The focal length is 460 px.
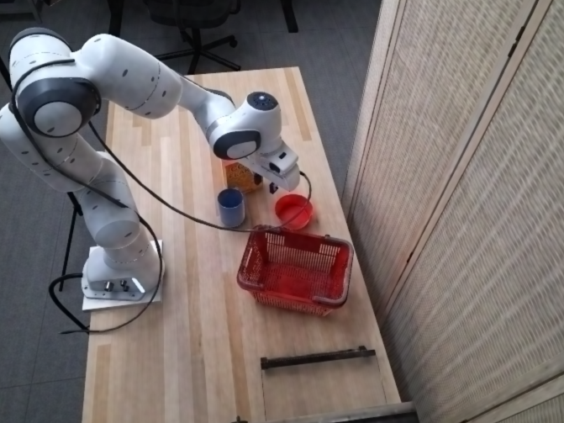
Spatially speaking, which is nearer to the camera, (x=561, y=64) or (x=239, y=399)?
(x=561, y=64)

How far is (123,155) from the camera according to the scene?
1.604 metres

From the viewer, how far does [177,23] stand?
8.547 feet

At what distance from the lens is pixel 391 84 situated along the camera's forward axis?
118.4 centimetres

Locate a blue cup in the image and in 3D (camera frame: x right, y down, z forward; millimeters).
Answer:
(232, 210), at (-146, -3, 1365)

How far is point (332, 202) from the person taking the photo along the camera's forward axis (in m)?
1.507

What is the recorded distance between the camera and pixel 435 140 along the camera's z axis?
3.283 ft

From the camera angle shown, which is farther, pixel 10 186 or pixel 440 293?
pixel 10 186

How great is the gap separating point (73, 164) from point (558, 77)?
815 millimetres

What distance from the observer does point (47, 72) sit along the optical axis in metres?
0.718

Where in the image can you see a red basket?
[297, 298]

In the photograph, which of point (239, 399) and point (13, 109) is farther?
point (239, 399)

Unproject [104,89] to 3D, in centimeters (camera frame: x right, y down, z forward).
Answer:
(-30.0, -20.7, 78.4)

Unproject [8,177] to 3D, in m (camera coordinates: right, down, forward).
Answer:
(-1.490, -0.188, 2.543)

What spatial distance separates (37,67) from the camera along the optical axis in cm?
71.7

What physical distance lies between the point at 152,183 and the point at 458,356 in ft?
3.452

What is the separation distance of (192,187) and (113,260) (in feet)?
1.413

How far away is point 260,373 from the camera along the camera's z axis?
1175 millimetres

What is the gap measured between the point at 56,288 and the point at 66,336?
0.252 m
